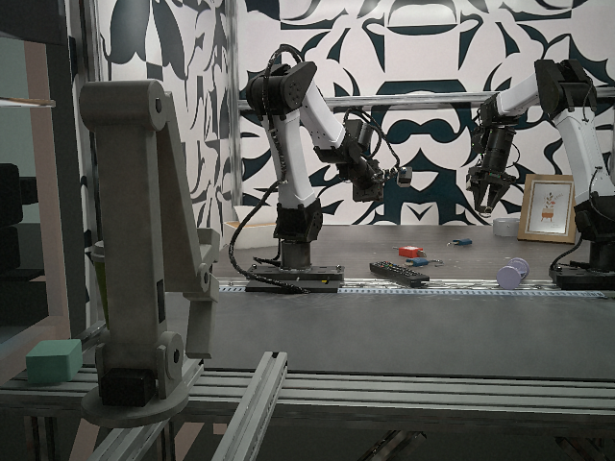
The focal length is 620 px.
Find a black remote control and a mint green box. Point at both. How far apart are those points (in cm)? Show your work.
Black remote control: at (407, 279), depth ≈ 122.2 cm
Mint green box: at (69, 358), depth ≈ 80.6 cm
Gap in the image plane ≈ 51.3 cm
Depth gap = 122.2 - 80.6 = 41.6 cm
Straight-line distance = sqrt(gap in the image plane^2 + depth gap^2) = sqrt(51.3^2 + 41.6^2) = 66.0 cm
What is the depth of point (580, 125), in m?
1.241
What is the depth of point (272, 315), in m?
1.061
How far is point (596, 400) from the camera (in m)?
0.729
